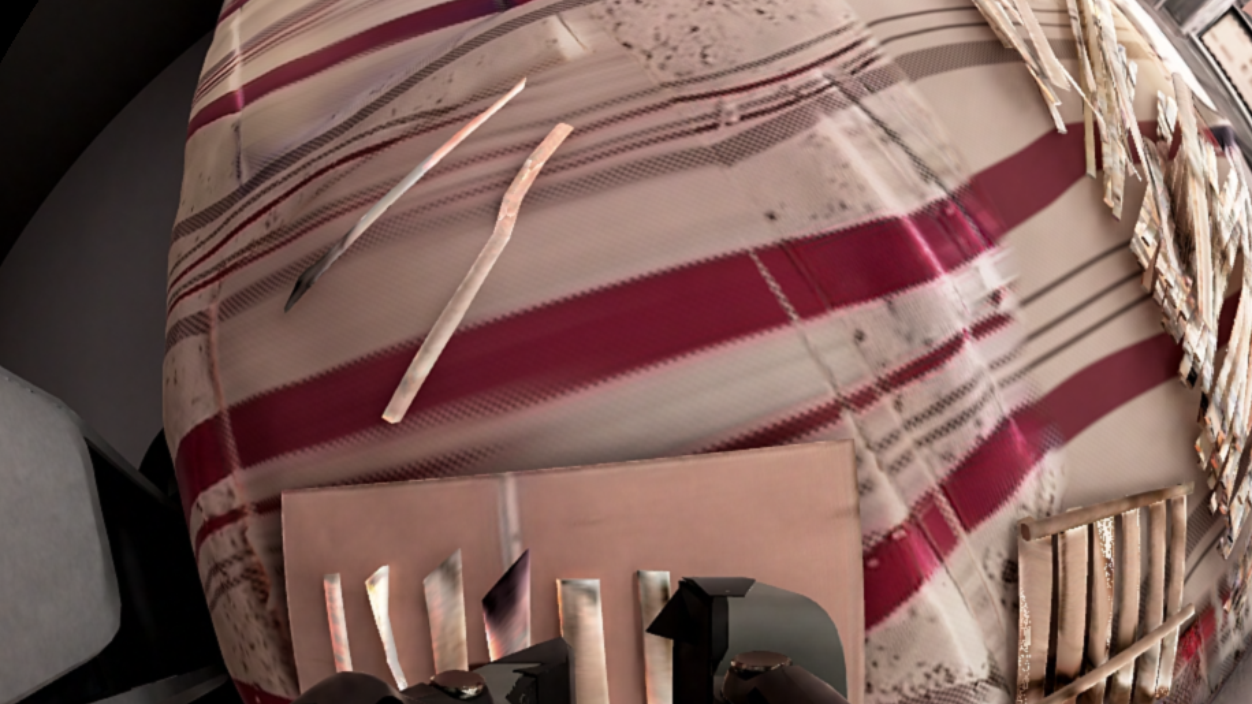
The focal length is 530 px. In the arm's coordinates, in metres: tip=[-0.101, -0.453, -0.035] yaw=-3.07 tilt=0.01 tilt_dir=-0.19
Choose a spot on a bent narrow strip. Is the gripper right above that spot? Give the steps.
Bent narrow strip: pixel (472, 287)
Where the gripper would land: (628, 655)
Error right in the picture: about -0.052 m
Error up in the picture: about 0.110 m
Picture right, in the arm's axes = (cos(yaw), sin(yaw)) = (cos(-3.07), sin(-3.07)) = (-0.997, -0.072)
Picture up, in the arm's axes = (-sin(yaw), cos(yaw)) = (0.072, -0.997)
Move = error right * picture right + error up * picture up = -0.052 * (-0.997, -0.072) + 0.110 * (0.072, -0.997) = (0.060, -0.106) m
Target = tip + move = (-0.101, -0.453) + (0.060, -0.106) = (-0.041, -0.559) m
Length of the move = sqrt(0.060^2 + (-0.106)^2) = 0.122 m
Lined up (within 0.02 m)? 0.122 >= 0.02, so no
